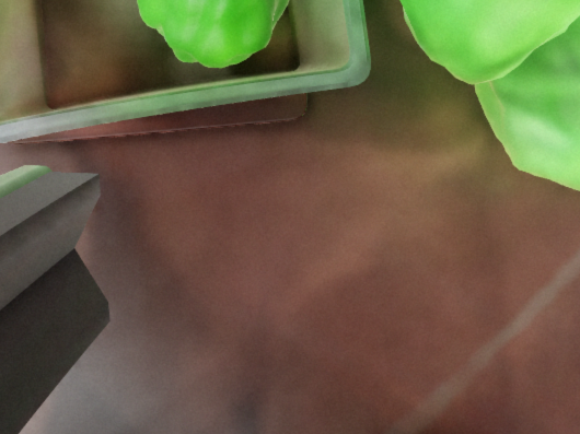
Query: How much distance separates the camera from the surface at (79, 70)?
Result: 41.3 cm
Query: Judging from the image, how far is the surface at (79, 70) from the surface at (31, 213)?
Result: 36.5 cm
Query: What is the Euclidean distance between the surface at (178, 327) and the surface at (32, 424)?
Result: 12.4 cm
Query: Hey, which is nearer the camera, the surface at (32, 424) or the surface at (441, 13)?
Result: The surface at (441, 13)
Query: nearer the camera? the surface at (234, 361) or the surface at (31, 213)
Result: The surface at (31, 213)
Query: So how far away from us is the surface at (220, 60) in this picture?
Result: 36.3 cm
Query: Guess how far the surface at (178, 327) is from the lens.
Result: 44.6 cm
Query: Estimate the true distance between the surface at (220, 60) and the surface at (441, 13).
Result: 12.4 cm
